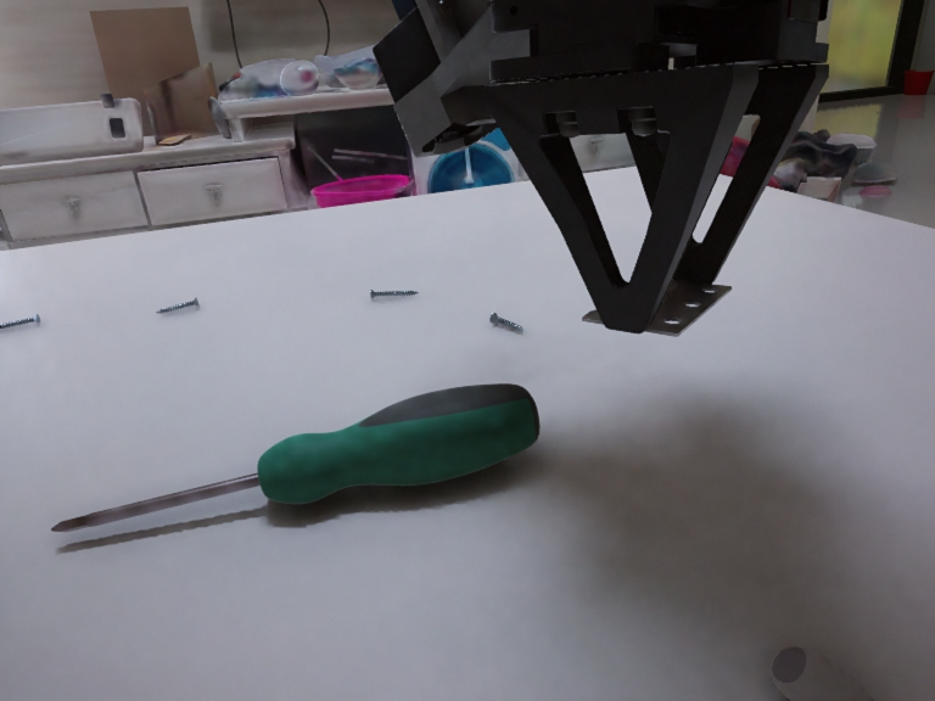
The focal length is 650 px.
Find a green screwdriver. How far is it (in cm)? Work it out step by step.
Pixel: (503, 419)
Edge pixels: (55, 531), (538, 411)
Size in pixels = sqrt((538 - 55)**2 + (531 - 411)**2) = 498 px
Physical size ~ 18.1 cm
Distance = focal length * physical size / size in pixels = 650 * 18.1 / 498 = 23.6 cm
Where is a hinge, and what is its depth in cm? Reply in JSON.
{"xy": [678, 298], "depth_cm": 22.5}
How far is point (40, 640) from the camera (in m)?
0.198
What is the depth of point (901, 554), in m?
0.205
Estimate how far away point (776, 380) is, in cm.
30.8
